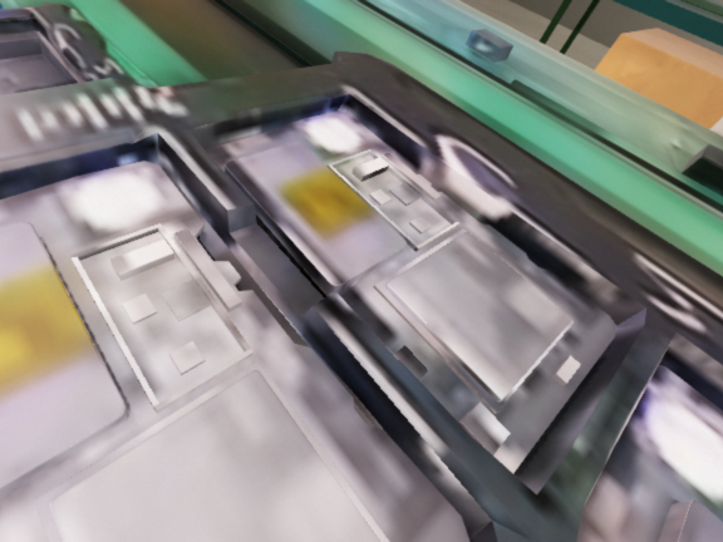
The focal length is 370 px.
Give me the depth of the spot at pixel (540, 531). I need it in inches. 2.7 inches
What's farther from the viewpoint: the spot at pixel (595, 492) or the spot at pixel (508, 291)? the spot at pixel (508, 291)
What is the direct line distance between the spot at pixel (531, 515) and the spot at pixel (508, 291) in inches? 2.3 inches
Which is more close to camera, the spot at pixel (721, 468) or the spot at pixel (531, 515)? the spot at pixel (531, 515)
Work out how far the spot at pixel (721, 468) is from the spot at pixel (367, 111). I need it in inches. 6.1 inches
How much further from the camera does the spot at pixel (367, 111) appear to be than the spot at pixel (195, 343) in inches? 3.0 inches
